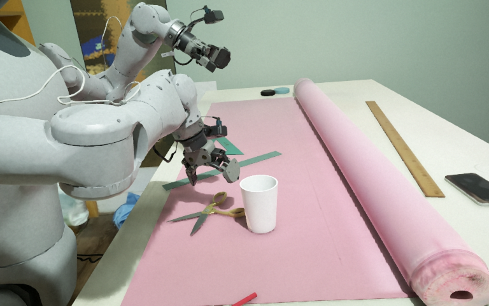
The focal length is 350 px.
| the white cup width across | 0.073m |
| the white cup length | 0.130m |
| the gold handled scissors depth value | 0.856m |
